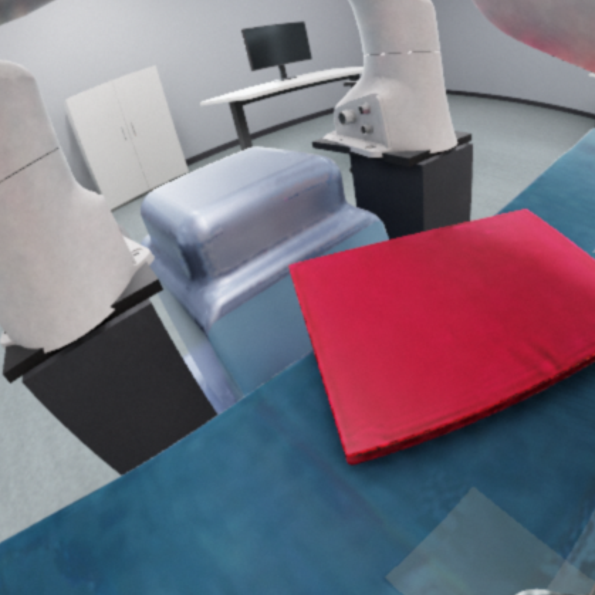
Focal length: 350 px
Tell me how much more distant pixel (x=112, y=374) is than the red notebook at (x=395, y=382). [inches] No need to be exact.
Pixel (x=112, y=374) is 5 inches farther back.

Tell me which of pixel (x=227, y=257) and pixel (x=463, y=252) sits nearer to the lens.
Pixel (x=463, y=252) sits closer.

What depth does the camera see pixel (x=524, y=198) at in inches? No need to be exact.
Maybe 12 inches.

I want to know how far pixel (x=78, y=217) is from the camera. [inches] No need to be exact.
Estimated at 10 inches.

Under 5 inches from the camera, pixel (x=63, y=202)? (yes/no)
No

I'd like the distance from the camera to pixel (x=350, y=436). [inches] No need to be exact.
The camera is 6 inches from pixel (x=350, y=436).

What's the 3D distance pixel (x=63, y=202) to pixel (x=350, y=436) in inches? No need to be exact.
Close to 10 inches.

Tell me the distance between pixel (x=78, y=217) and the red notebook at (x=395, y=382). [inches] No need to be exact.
approx 10 inches

